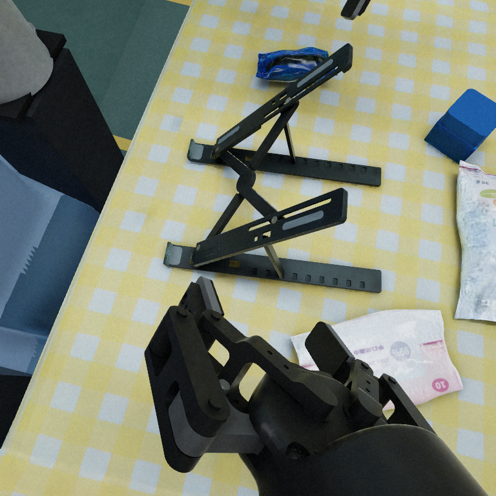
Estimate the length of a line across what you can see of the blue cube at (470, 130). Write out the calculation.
Actual span ~ 6.1 cm
Edge pixels: (447, 110), (483, 141)
Apparent span = sqrt((483 - 447)**2 + (141 - 110)**2) = 48 px
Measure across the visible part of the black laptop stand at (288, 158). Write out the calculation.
Actual span ~ 26.8 cm
Edge pixels: (189, 146), (381, 170)
Apparent span = sqrt((381 - 189)**2 + (170 - 146)**2) = 193 px
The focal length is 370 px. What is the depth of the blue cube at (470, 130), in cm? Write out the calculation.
Distance = focal length * actual span / apparent span = 370 * 6.1 / 48 = 47.0 cm
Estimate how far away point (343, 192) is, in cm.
28.1
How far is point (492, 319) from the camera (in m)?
0.424
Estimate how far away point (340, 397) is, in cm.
16.7
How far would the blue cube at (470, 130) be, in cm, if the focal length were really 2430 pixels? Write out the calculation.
Distance = focal length * actual span / apparent span = 2430 * 6.1 / 48 = 308.8 cm
